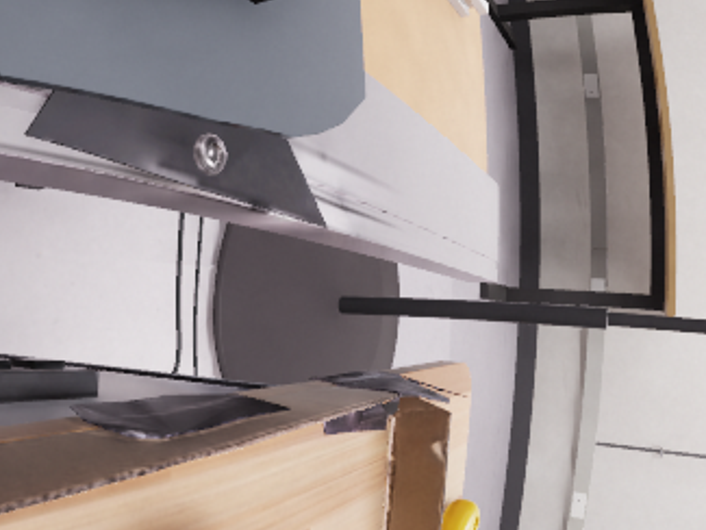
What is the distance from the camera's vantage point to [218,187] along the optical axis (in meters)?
0.132

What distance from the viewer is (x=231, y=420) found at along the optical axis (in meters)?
0.125

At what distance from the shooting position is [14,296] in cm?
60.8

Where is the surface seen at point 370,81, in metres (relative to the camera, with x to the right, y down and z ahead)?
(0.007, -0.065, 0.205)

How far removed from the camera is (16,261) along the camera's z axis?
613 mm

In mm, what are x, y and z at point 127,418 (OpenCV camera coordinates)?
(-47, 31, 114)

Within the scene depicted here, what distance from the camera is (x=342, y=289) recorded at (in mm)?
1189

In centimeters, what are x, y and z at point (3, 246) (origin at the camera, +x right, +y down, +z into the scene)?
(-39.1, -3.5, 59.8)

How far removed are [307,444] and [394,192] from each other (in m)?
0.096

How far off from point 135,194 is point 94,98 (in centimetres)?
2.8

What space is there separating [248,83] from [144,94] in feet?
0.113

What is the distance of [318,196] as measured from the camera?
0.570ft

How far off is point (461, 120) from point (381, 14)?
4.47 inches

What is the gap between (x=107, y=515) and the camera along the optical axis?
0.108 meters

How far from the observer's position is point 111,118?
105 millimetres

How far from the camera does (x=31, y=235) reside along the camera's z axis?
0.633m
